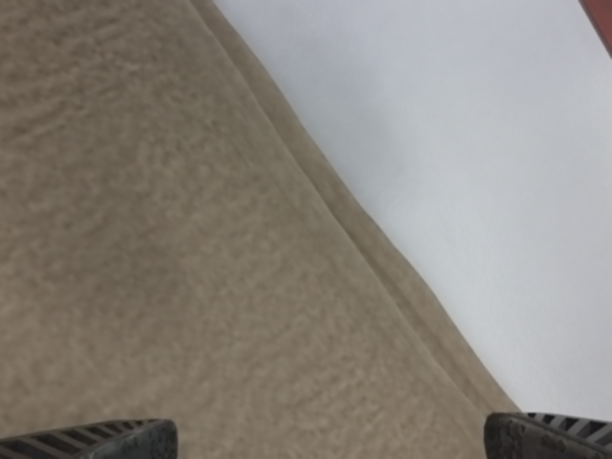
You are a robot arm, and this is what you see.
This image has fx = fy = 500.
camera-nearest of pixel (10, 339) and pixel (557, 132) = pixel (10, 339)
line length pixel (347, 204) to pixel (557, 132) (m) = 0.125
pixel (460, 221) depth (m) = 0.200
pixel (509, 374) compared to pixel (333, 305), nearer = pixel (333, 305)
